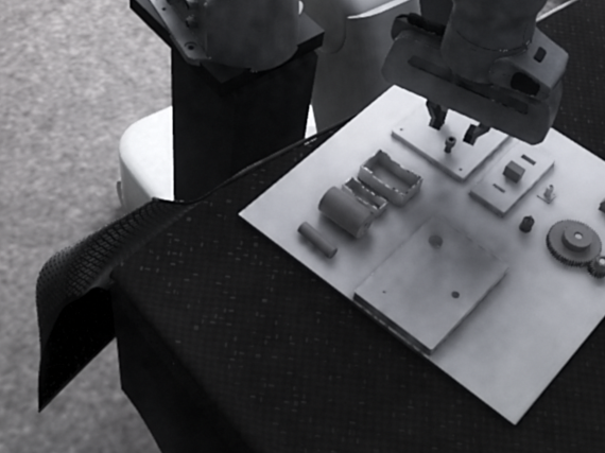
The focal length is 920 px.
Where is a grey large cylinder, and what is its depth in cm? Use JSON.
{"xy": [345, 216], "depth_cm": 103.6}
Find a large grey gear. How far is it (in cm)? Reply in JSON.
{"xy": [566, 250], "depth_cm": 105.6}
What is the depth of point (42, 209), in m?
2.028
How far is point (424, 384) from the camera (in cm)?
96.7
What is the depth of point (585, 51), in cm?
126.7
